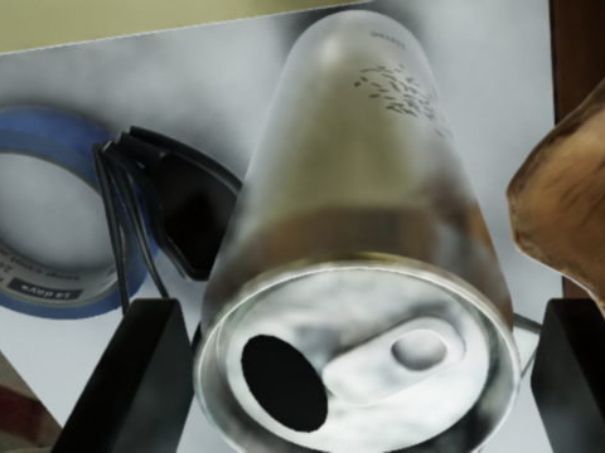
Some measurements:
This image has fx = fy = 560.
1. What's the approach distance from the fingertips to point [271, 147], in inches? Digits only.
1.3
2. How far do I need to slide sideways to line up with point [257, 77], in inches?
left: 1.6
3. For alignment with point [271, 147], what lateral step should the arm take, in inches?
left: 0.7
